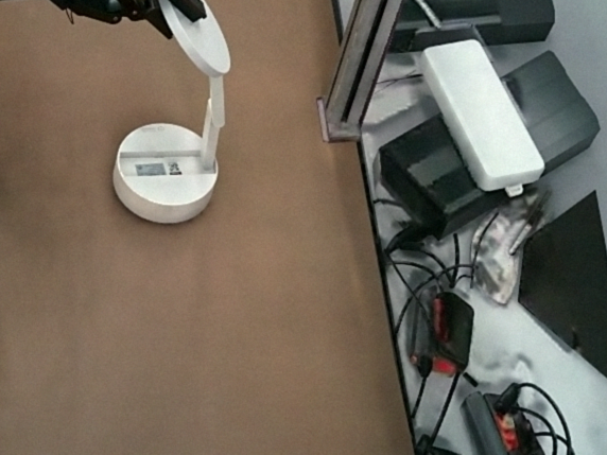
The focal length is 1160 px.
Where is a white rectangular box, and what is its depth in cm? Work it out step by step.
Position in the image: (448, 67)
Opposite edges: (452, 132), (511, 102)
Size in the image = √((511 - 452)² + (132 - 102)²) = 66 px
True size ≈ 8.5 cm
Distance from the camera = focal length · true size / size in the image = 1160 · 8.5 / 66 = 149.4 cm
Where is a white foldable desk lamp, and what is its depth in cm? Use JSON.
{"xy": [173, 161], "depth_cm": 133.7}
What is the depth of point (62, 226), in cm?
129.6
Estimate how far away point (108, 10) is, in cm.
108.3
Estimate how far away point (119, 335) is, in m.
1.215
